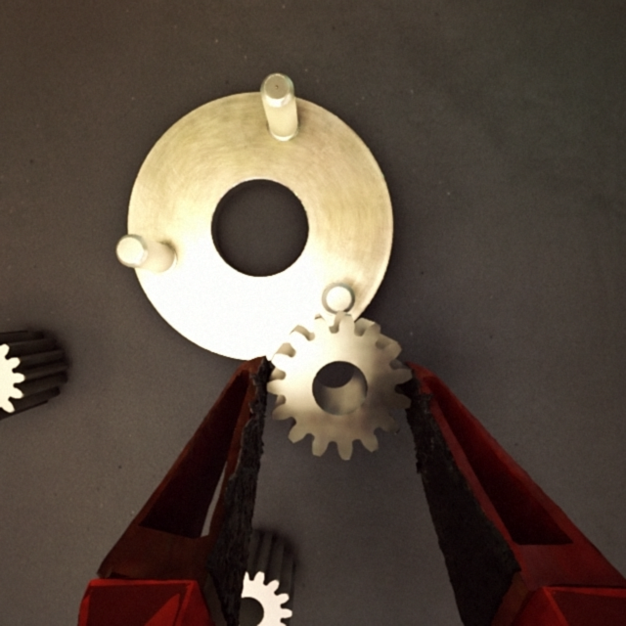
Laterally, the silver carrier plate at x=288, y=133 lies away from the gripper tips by 2.2 centimetres to the left.
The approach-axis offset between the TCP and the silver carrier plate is 8.9 centimetres.
